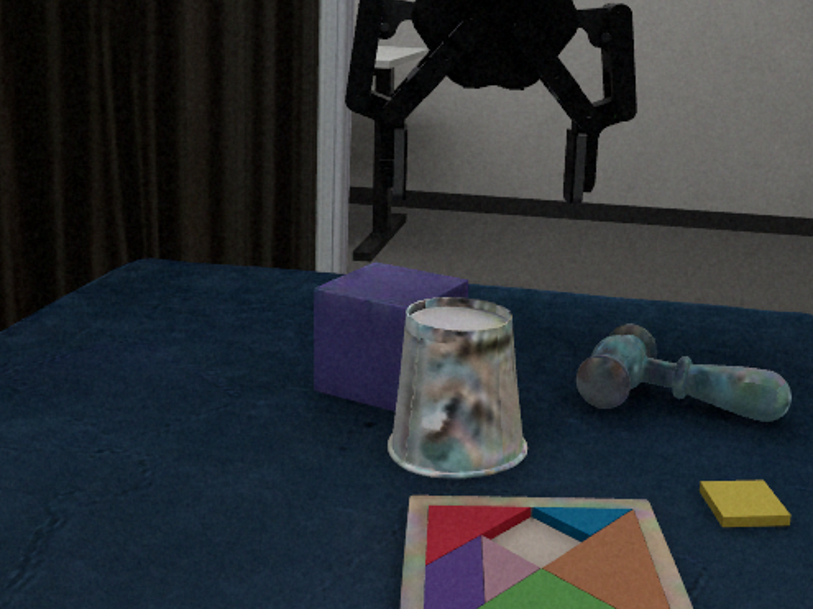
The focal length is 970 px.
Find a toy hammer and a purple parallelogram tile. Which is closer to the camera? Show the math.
Toy hammer: pixel (634, 353), depth ~ 61.9 cm
Purple parallelogram tile: pixel (457, 591), depth ~ 40.2 cm
Comparison: 40.2 < 61.9
Closer: purple parallelogram tile
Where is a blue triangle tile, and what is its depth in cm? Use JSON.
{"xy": [592, 522], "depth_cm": 45.9}
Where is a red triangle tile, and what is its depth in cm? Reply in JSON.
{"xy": [440, 534], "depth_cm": 44.4}
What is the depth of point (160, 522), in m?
0.458
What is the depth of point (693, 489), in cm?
51.2
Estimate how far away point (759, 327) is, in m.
0.772
